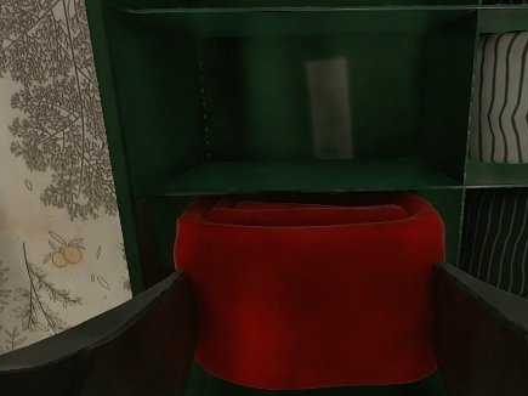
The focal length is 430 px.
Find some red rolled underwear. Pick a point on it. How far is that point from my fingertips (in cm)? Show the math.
Where the fingertips would meet: at (310, 257), depth ≈ 14.5 cm
Red rolled underwear: at (359, 297), depth ≈ 13.0 cm
Forward = object depth - fingertip depth = 13.0 - 14.5 = -1.5 cm
Right of the fingertips ≈ 1.5 cm
Down from the fingertips ≈ 1.1 cm
Distance = sqrt(forward^2 + right^2 + down^2) = sqrt((-1.5)^2 + 1.5^2 + 1.1^2) = 2.4 cm
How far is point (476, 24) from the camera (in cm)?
14.2
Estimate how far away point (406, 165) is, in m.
0.197
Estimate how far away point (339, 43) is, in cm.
20.3
